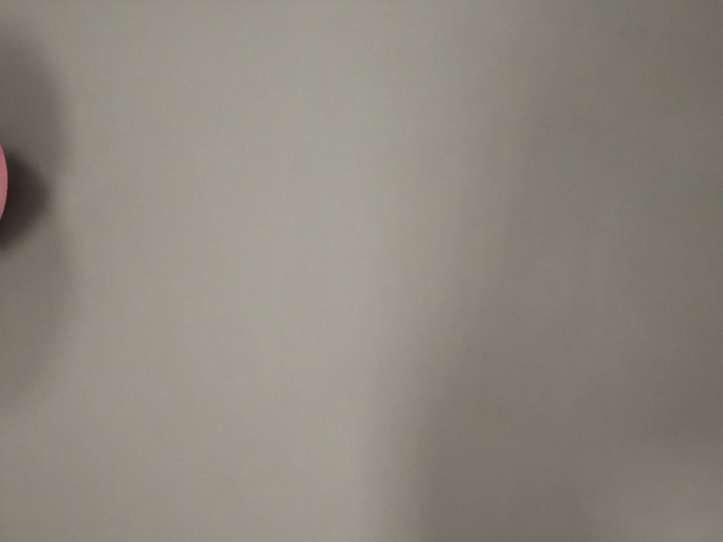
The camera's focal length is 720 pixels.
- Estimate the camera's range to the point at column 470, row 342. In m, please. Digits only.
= 0.222
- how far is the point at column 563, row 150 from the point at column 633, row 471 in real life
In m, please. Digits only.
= 0.097
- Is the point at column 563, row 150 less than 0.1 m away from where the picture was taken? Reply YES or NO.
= NO
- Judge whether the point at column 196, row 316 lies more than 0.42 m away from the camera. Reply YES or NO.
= NO
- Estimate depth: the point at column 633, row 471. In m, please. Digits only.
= 0.208
